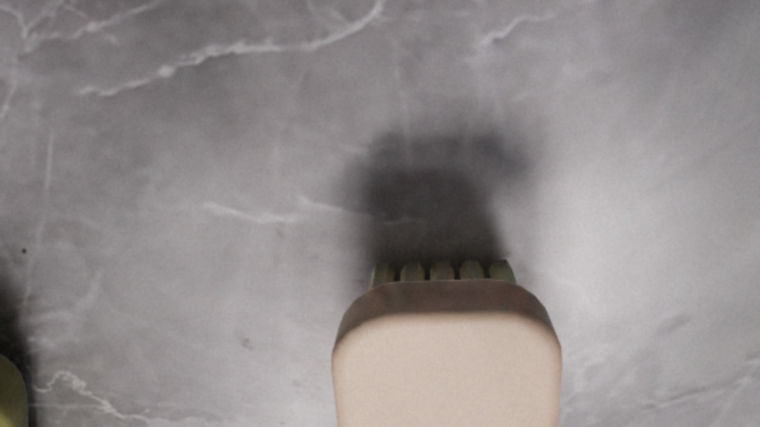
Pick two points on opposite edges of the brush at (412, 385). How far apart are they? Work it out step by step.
Physical size ≈ 5.5 cm
Endpoints: (332, 385), (561, 385)
Apparent size = 561 − 332 = 229 px
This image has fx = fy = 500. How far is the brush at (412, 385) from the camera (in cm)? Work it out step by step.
Distance = focal length × physical size / apparent size = 500 × 5.5 / 229 = 12.0 cm
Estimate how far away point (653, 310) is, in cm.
16.1
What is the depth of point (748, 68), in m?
0.135
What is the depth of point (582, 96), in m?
0.137
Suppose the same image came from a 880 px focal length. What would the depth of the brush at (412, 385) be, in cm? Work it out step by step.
Distance = focal length × physical size / apparent size = 880 × 5.5 / 229 = 21.1 cm
